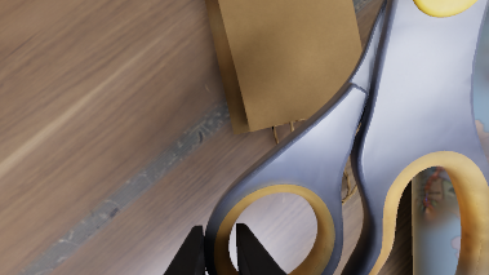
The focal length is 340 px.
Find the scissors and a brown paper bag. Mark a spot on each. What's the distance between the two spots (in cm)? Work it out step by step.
Scissors: at (401, 70), depth: about 8.1 cm
Brown paper bag: at (275, 5), depth: about 28.6 cm
Difference in the image plane: about 11.7 cm
Depth difference = 28.6 - 8.1 = 20.5 cm
Distance = sqrt(difference in the image plane^2 + depth difference^2) = sqrt(11.7^2 + 20.5^2) = 23.6 cm
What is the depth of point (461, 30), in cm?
7.7
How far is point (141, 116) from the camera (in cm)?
33.3
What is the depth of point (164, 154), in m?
0.333
